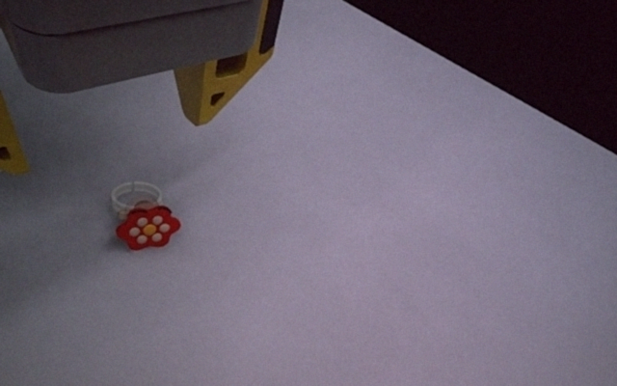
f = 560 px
farther from lens, pixel 240,293 or pixel 376,5: pixel 376,5
closer one (pixel 118,63, pixel 505,189): pixel 118,63
point-to-point distance pixel 376,5–pixel 40,85: 60.4 inches
camera proximity pixel 40,85 vs pixel 162,85: pixel 40,85
pixel 505,189 to pixel 118,63 dist: 10.0 inches
depth reading for pixel 127,260: 8.5 inches
distance from pixel 240,293 to pixel 162,85: 5.5 inches
